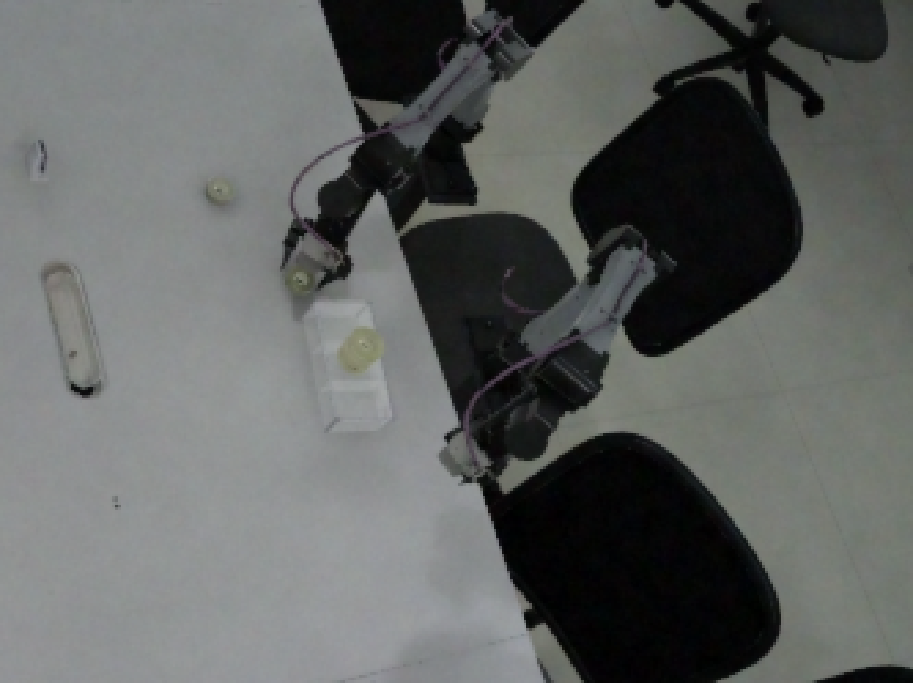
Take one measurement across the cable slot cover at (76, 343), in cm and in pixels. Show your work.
Actual size: about 18.8 cm
Endpoints: (58, 271), (87, 386)
Size in the image = sqrt((87 - 58)^2 + (386 - 271)^2) = 119 px
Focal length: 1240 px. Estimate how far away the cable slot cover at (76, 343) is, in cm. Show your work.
Distance = focal length * actual size / size in the image = 1240 * 18.8 / 119 = 195.9 cm
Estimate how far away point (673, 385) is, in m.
3.360
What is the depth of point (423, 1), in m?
2.883
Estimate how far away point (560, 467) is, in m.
2.079
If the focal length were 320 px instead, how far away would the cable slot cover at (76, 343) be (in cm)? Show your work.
Distance = focal length * actual size / size in the image = 320 * 18.8 / 119 = 50.6 cm
